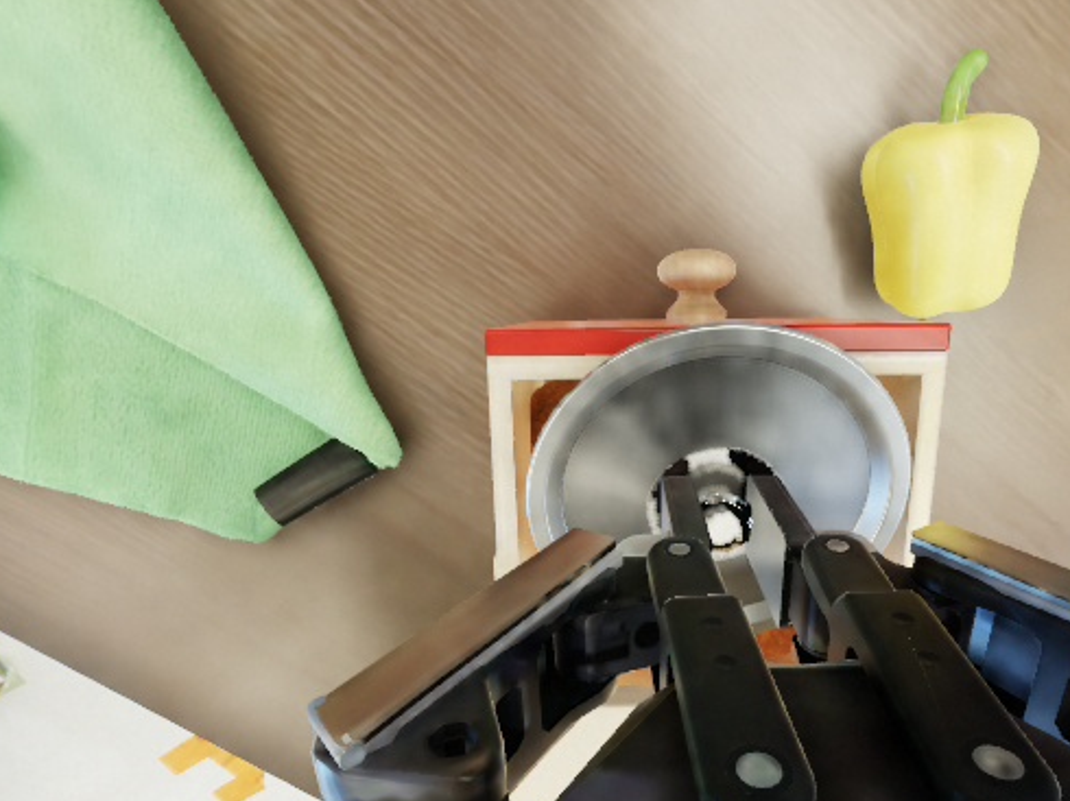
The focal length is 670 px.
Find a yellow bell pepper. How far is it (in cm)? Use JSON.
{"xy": [937, 252], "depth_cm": 20.3}
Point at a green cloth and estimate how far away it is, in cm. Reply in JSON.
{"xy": [97, 212], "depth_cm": 23.0}
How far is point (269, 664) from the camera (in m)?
0.301
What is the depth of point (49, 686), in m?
1.146
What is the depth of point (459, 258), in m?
0.242
